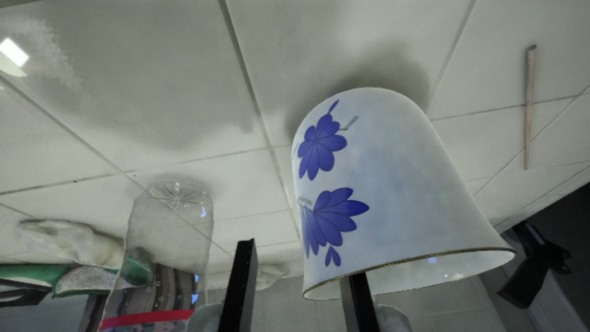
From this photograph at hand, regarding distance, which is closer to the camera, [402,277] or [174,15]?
[174,15]

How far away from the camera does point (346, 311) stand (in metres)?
0.102

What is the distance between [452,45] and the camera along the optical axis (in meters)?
0.134

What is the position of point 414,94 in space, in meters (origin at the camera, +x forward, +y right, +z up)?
(0.159, 0.075, 0.045)

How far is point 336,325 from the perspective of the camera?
51.7 centimetres

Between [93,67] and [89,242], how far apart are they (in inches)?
8.14

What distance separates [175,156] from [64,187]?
0.096 meters

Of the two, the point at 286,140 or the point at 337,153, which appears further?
the point at 286,140

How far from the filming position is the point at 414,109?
12.5 cm

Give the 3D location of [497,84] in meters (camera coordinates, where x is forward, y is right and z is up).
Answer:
(0.161, 0.128, 0.052)

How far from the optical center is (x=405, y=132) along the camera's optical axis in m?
0.110

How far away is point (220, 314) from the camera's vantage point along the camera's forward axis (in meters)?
0.089

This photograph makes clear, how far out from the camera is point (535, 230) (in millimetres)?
477

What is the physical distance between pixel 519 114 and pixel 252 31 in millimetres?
202

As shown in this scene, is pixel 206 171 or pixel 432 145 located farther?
pixel 206 171

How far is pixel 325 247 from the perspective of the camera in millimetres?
100

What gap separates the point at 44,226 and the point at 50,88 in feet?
0.588
